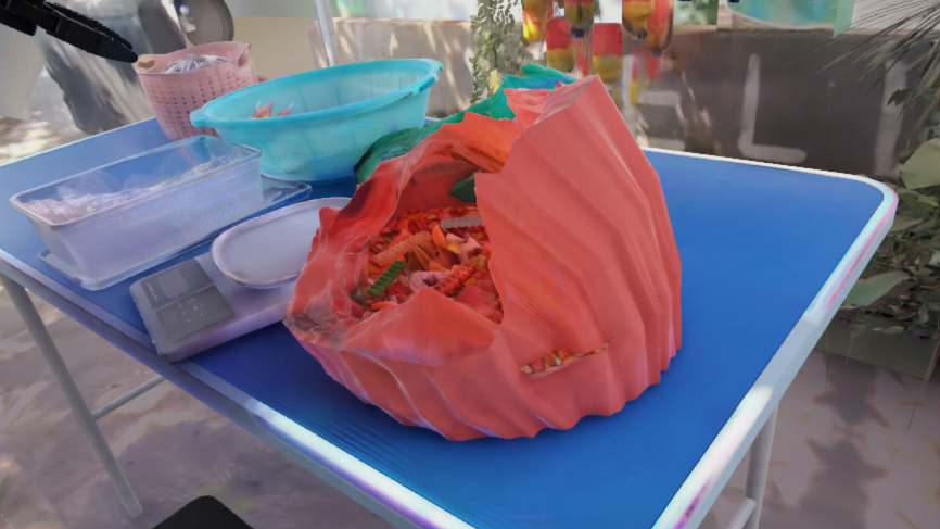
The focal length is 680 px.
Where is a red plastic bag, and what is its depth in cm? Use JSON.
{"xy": [587, 291], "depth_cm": 40.1}
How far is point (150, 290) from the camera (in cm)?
62.9
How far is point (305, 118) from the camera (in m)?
0.750
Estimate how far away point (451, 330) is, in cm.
39.1
